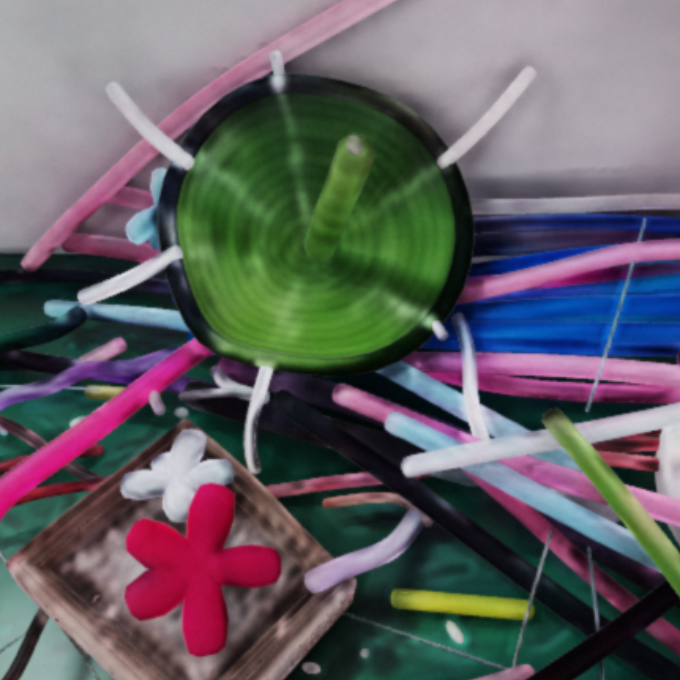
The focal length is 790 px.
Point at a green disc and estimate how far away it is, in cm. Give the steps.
Pixel: (324, 259)
Edge pixels: (126, 234), (466, 280)
Apparent span = √((466 − 126)² + (280 − 234)²) = 343 px
Actual span ≈ 12.6 cm
Depth = focal length × actual span ÷ apparent span = 790 × 12.6 ÷ 343 = 29.0 cm
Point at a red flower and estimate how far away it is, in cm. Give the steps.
Pixel: (153, 594)
Edge pixels: (154, 618), (234, 515)
Apparent span = √((234 − 154)² + (618 − 515)²) = 130 px
Actual span ≈ 4.0 cm
Depth = focal length × actual span ÷ apparent span = 790 × 4.0 ÷ 130 = 24.3 cm
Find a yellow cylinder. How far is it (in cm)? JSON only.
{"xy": [470, 605], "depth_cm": 27.3}
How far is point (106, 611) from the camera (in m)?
0.261
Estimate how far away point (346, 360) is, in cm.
28.5
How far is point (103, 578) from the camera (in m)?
0.268
